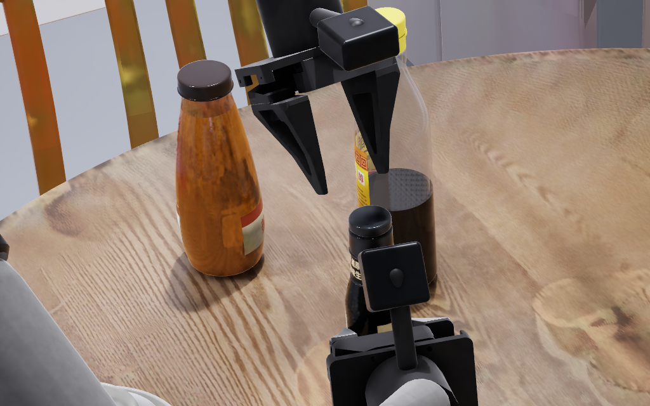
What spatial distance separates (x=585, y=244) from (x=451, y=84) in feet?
0.989

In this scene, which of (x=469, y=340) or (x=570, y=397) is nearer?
(x=469, y=340)

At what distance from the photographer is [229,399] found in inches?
65.29

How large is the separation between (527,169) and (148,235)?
0.354m

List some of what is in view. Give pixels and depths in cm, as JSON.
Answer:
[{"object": "orange-brown sauce bottle", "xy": [205, 143], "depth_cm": 172.3}, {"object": "chair", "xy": [39, 102], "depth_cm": 219.2}]

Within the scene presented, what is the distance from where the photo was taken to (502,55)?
6.823 feet

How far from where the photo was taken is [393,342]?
4.708 feet

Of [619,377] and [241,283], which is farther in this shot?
[241,283]

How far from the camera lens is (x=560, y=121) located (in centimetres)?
197.0

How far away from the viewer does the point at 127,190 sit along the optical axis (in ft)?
6.303

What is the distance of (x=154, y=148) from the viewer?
6.494 feet

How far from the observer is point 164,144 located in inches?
78.11

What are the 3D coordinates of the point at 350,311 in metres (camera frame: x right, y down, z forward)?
(0.018, 0.079, 1.491)

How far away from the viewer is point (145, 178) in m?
1.936

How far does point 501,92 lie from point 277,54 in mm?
616

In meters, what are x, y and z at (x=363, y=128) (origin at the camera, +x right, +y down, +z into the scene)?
(0.028, -0.054, 1.480)

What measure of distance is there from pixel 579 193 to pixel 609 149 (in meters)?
0.079

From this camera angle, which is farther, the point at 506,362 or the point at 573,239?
the point at 573,239
